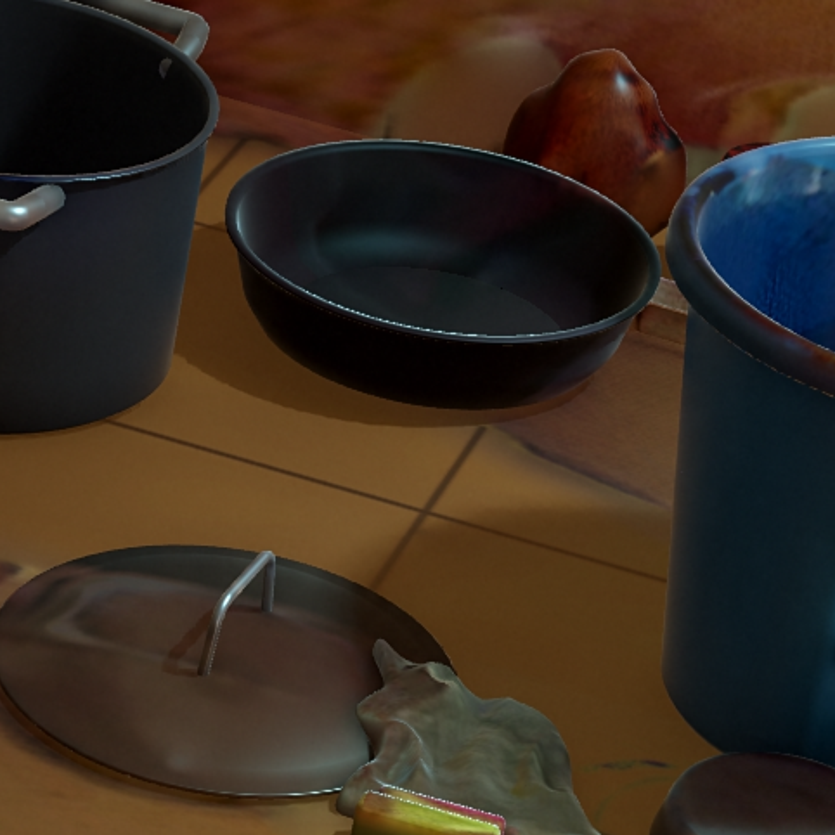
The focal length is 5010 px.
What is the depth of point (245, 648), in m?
2.597
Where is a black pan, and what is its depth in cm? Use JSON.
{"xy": [478, 323], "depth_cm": 301.4}
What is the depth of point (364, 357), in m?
2.869
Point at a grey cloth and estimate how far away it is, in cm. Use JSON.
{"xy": [522, 782], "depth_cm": 254.2}
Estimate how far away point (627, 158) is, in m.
3.093
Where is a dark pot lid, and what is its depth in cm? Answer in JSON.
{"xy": [226, 673], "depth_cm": 257.4}
